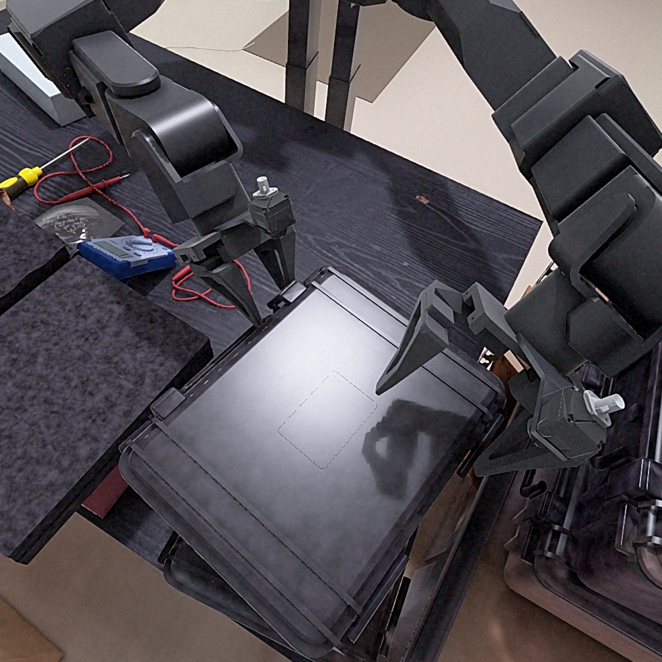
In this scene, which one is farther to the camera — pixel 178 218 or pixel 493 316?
pixel 178 218

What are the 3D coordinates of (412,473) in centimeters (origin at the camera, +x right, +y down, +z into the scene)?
(6.3, 11.1, 39.0)

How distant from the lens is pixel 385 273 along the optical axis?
0.81m

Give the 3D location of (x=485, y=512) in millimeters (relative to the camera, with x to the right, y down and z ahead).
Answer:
(167, 196, 543)

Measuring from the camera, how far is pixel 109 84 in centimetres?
43.5

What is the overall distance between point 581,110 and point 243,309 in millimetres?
349

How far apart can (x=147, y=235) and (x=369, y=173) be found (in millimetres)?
414

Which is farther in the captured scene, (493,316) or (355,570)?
(355,570)

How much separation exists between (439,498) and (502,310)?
673 millimetres

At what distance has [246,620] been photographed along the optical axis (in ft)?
1.46

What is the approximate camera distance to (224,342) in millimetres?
714

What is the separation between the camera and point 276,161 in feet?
3.01

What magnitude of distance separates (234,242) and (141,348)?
0.16m

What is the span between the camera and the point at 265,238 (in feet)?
1.49

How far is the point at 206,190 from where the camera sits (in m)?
0.42

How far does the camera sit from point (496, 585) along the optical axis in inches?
20.03

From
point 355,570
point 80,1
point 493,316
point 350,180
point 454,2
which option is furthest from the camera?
point 350,180
